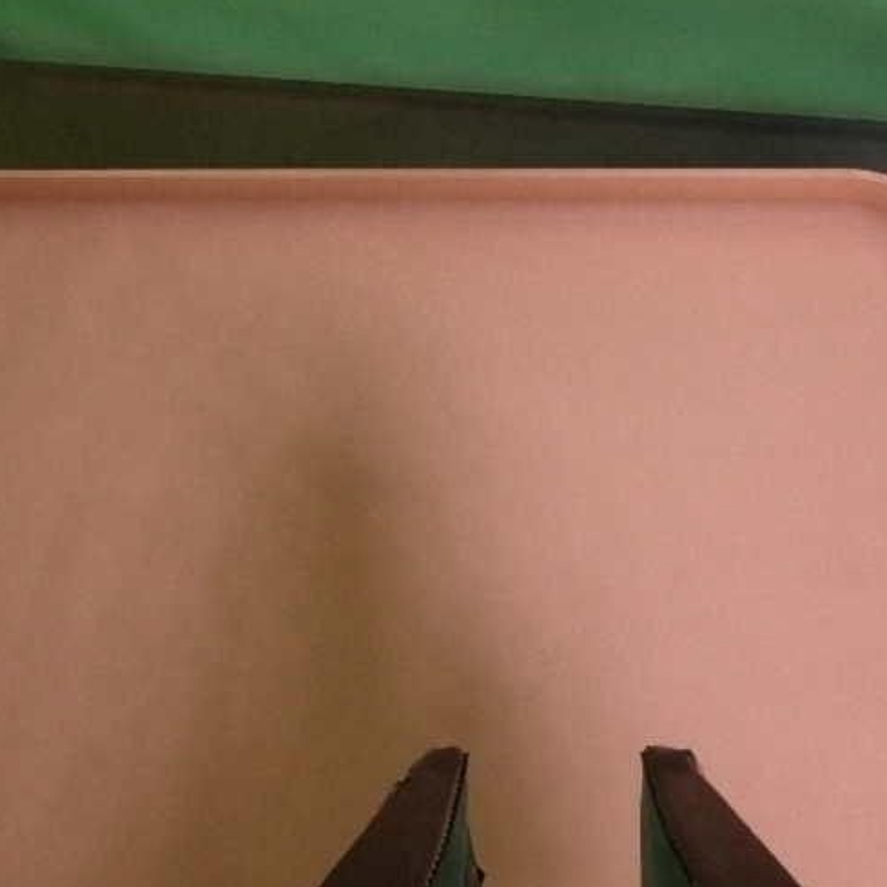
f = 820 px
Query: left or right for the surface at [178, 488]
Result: left
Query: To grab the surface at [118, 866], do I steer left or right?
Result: left
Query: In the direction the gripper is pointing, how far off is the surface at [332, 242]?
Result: 0.160 m
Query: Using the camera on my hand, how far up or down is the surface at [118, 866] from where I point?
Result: 0.105 m down
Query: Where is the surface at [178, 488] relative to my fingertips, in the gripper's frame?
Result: 0.098 m to the left, 0.024 m down, 0.132 m forward
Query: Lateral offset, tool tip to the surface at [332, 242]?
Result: 0.059 m to the left
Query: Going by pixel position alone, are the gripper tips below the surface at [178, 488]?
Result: yes
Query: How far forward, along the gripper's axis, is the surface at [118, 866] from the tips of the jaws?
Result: 0.089 m
